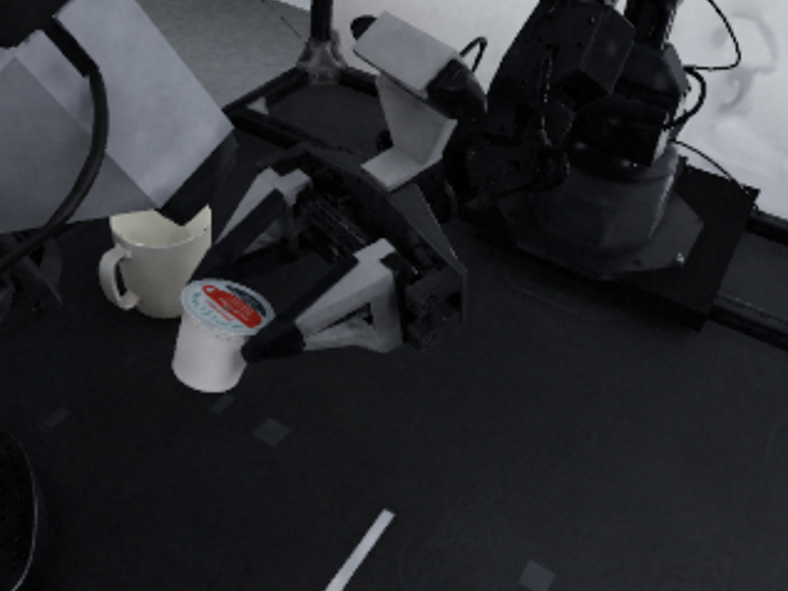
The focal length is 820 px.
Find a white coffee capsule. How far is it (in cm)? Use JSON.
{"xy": [224, 333], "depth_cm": 41.9}
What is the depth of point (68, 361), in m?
0.653
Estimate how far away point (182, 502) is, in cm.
56.4
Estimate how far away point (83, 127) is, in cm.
20.2
